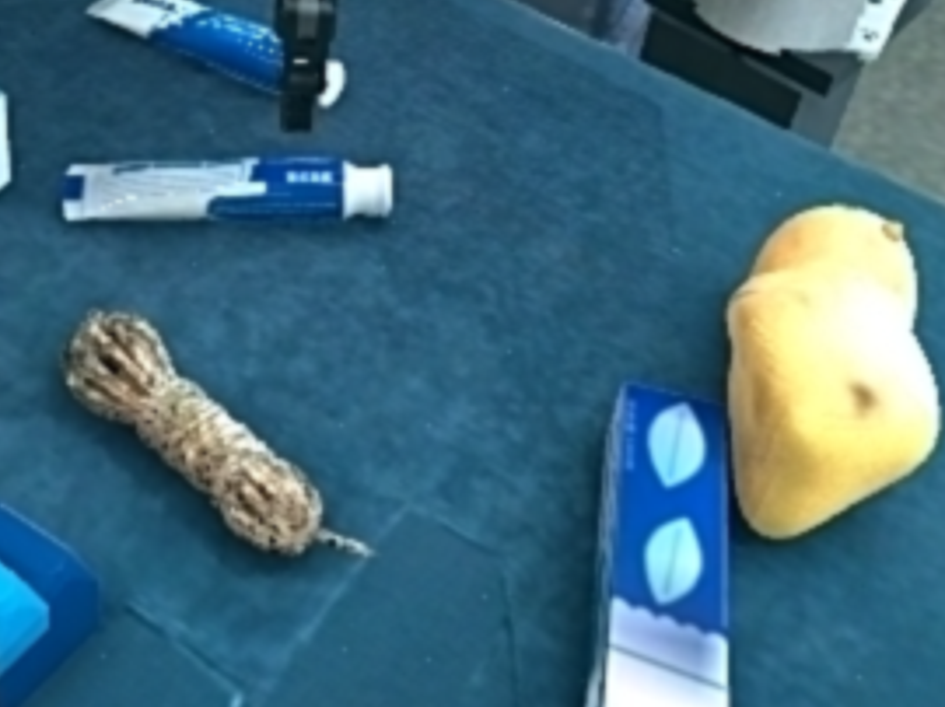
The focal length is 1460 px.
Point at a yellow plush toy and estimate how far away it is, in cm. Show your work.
Location: (817, 337)
Opposite edges: (728, 378), (926, 363)
Apparent size = sqrt((926 - 728)^2 + (378 - 363)^2) = 199 px
Real size: about 10.3 cm
Distance = focal length * real size / apparent size = 1460 * 10.3 / 199 = 75.6 cm
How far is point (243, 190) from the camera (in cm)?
89.5
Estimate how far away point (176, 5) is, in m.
1.035
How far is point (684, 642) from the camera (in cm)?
67.4
